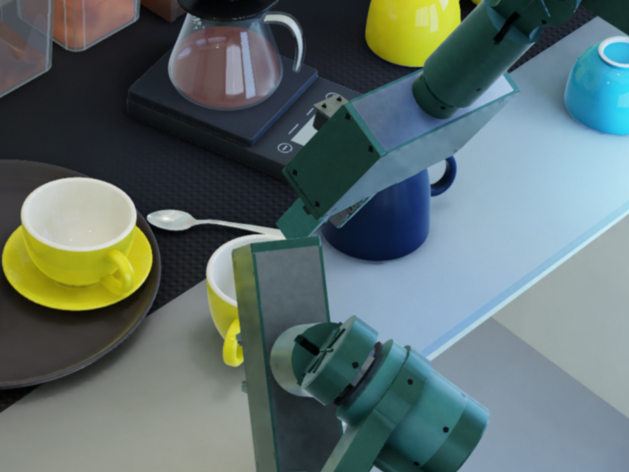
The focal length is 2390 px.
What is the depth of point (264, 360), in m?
1.47
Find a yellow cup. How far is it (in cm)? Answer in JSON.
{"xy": [65, 243], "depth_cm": 202.4}
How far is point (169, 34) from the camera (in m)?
2.28
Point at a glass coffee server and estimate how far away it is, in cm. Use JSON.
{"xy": [207, 46], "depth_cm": 212.2}
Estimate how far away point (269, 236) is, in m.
1.96
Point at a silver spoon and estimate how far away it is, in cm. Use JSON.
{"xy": [172, 224], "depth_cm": 208.1}
